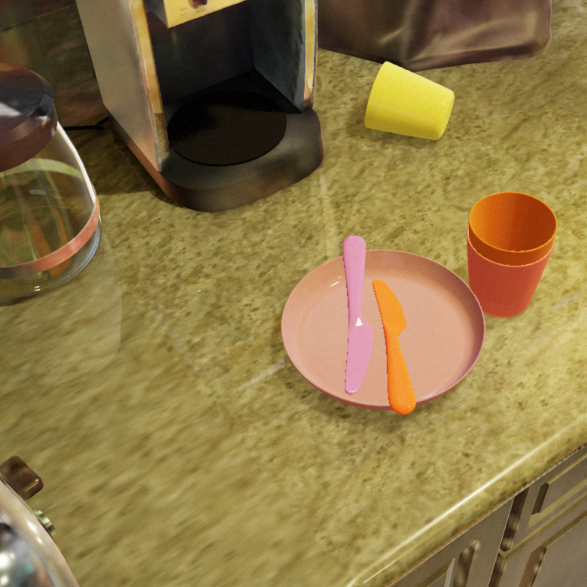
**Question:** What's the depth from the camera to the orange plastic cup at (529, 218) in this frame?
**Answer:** 0.829 meters

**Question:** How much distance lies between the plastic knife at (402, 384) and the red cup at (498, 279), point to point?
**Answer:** 0.128 meters

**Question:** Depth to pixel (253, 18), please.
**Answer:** 1.036 meters

